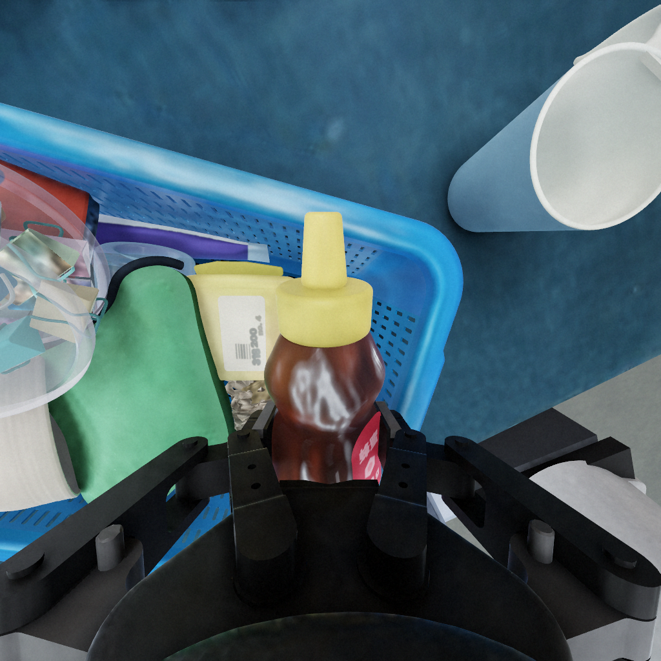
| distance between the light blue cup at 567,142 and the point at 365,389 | 22.3cm. |
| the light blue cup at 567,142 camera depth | 17.8cm. |
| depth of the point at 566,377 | 28.4cm. |
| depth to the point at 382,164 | 22.2cm. |
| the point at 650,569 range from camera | 5.4cm. |
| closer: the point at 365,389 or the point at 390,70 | The point at 365,389. |
